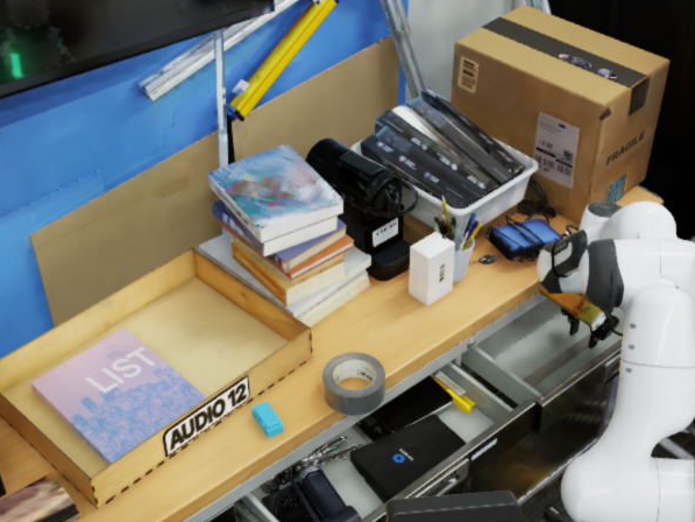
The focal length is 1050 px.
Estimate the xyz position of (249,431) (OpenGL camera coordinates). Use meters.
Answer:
(-0.174, -0.303, -1.860)

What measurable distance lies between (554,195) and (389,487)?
2.605 ft

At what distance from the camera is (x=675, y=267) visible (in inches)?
60.68

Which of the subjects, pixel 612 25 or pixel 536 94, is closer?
pixel 536 94

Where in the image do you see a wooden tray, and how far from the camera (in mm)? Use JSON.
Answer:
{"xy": [214, 333], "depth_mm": 2050}

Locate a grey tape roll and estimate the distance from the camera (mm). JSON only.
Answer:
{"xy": [334, 367], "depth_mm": 1913}

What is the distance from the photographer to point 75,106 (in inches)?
86.42

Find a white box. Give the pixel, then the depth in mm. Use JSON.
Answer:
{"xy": [439, 281], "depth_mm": 2096}

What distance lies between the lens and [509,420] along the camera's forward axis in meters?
1.98

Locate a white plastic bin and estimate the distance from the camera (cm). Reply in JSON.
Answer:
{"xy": [496, 200], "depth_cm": 219.8}

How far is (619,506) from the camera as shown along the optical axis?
1.47 metres

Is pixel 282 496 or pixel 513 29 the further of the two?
pixel 513 29

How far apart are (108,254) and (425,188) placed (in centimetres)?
76.1

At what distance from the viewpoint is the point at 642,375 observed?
1475mm

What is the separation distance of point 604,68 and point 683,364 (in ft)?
3.07

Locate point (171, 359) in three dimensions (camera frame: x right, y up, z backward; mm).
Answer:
(-335, -188, -1996)

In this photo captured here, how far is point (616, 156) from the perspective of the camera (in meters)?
2.26

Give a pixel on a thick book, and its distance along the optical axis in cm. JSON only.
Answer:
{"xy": [332, 221], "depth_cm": 200.3}

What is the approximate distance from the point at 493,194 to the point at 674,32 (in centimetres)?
70.3

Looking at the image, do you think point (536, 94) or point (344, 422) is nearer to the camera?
point (344, 422)

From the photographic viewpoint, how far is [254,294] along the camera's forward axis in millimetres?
2038

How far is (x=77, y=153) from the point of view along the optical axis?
225.7 cm
